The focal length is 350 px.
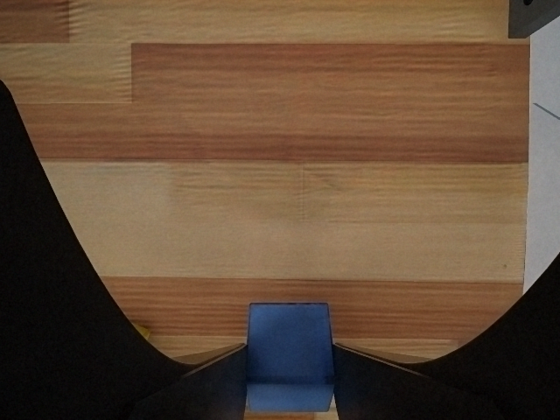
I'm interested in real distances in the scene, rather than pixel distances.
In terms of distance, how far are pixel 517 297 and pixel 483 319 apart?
0.021 m

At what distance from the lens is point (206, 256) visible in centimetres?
18.1

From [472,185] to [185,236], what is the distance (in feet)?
0.491

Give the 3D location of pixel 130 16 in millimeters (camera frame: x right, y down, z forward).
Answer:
(-76, -98, 177)

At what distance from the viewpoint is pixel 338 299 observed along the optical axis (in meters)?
0.181

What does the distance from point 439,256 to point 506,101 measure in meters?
0.085

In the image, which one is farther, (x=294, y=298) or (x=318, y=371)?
(x=294, y=298)

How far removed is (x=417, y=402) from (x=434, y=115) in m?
0.158

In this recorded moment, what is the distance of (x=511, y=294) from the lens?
0.179 m

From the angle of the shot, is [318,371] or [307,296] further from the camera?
[307,296]

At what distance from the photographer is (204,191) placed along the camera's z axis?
7.08 inches

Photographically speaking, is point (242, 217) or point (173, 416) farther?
point (242, 217)

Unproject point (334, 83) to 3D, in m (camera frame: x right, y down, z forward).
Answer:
(0.028, -0.064, 0.176)

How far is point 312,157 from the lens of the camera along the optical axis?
178 mm

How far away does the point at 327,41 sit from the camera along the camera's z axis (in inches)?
6.90

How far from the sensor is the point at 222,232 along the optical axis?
0.181 meters

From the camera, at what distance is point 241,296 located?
182 millimetres
